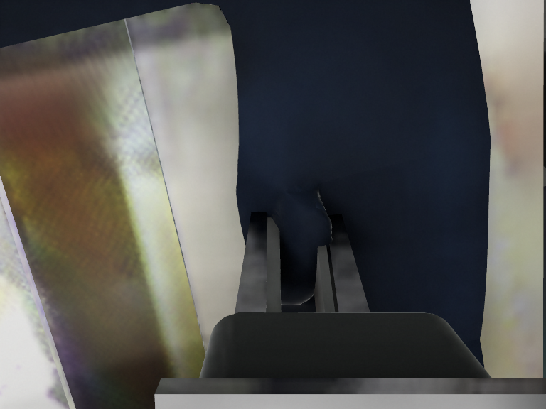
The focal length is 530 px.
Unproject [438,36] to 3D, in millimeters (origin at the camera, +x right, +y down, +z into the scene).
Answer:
(39, -40, 124)

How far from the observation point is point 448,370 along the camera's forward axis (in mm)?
40

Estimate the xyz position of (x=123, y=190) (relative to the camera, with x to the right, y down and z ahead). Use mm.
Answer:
(-50, -5, 176)

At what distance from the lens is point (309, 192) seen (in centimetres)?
12.4

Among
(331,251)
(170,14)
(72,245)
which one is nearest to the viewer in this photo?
(331,251)

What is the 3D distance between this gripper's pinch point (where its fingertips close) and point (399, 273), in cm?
3.0

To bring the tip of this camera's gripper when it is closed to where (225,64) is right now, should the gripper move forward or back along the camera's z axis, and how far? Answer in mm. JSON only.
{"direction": "forward", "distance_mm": 30}

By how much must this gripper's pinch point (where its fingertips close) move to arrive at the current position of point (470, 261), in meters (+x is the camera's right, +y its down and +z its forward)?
(0.048, 0.007, 0.006)

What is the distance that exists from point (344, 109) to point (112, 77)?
0.264ft

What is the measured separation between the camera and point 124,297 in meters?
0.19

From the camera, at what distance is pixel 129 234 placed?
181mm

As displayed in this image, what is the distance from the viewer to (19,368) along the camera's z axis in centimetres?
19.3

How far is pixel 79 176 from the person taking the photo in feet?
0.57

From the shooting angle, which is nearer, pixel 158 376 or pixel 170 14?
pixel 170 14

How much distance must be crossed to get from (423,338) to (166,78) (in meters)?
0.14

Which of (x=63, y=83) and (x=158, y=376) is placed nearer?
(x=63, y=83)

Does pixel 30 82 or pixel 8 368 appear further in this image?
pixel 8 368

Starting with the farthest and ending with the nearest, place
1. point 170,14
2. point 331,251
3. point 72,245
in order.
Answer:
point 72,245
point 170,14
point 331,251

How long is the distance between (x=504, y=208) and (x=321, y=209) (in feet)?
0.29

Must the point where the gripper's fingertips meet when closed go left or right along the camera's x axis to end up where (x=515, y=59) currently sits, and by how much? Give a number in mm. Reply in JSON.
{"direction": "right", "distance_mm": 70}

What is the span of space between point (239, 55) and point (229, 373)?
0.10 metres

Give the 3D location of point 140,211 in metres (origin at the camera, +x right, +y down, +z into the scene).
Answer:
(-0.045, 0.003, 0.178)

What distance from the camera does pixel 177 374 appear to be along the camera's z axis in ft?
0.65

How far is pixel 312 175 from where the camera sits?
126 mm

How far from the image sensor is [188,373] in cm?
19.7

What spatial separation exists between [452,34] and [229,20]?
53 millimetres

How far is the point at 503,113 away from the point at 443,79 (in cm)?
5.6
